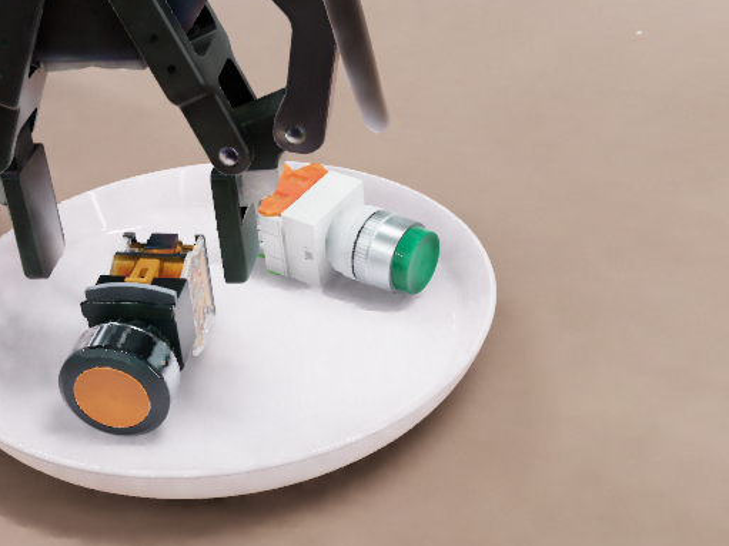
Out of the black orange switch at [137, 318] and the point at [635, 22], which is closer in? Answer in JSON.
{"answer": "black orange switch at [137, 318]"}
Which one is more in the foreground, the point at [398, 144] or the green push-button switch at [310, 240]? Answer in JSON.
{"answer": "green push-button switch at [310, 240]"}
Depth of the point at [716, 334] from the viewer? (Unit: cm) Answer in JSON.
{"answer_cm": 39.1}
what is distance of the point at [130, 315] to the camera
(Unit: cm) Answer in JSON.
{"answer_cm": 35.2}
How far is the black orange switch at [137, 318] away from the green push-button switch at [310, 240]? (Unit: cm) Answer in JSON.
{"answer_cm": 7.6}
